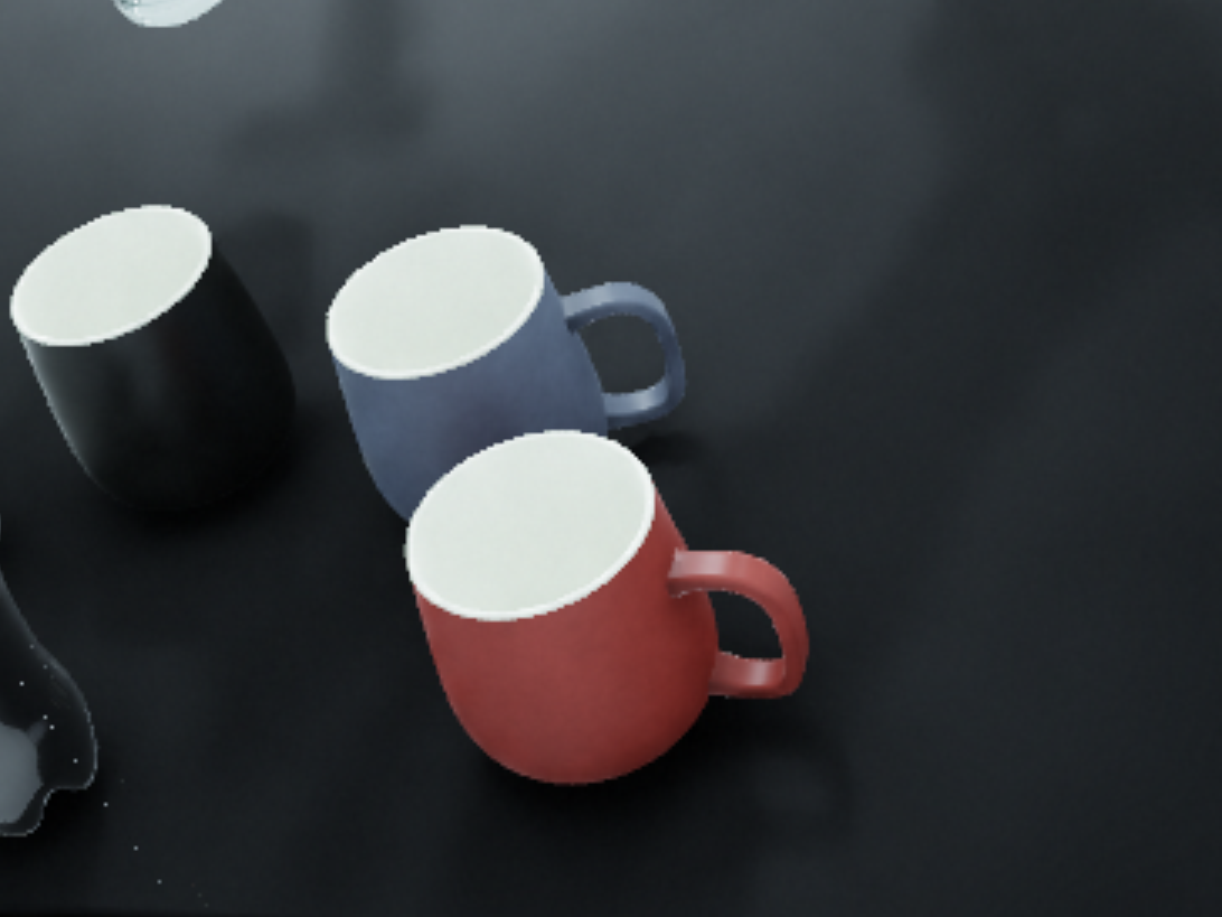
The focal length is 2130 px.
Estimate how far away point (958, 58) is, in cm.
93.3
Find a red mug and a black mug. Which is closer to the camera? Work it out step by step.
Red mug: pixel (609, 629), depth ≈ 65.1 cm
Black mug: pixel (162, 367), depth ≈ 80.0 cm
Comparison: 65.1 < 80.0
Closer to the camera: red mug
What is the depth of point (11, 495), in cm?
89.3
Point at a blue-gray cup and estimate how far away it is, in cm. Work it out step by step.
Pixel: (428, 354)
Edges: (346, 406), (639, 285)
Size in pixels = √((639 − 346)² + (406 − 285)²) = 317 px
Actual size ≈ 11.5 cm
Depth = focal length × actual size / size in pixels = 2130 × 11.5 / 317 = 77.3 cm
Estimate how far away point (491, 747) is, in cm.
69.2
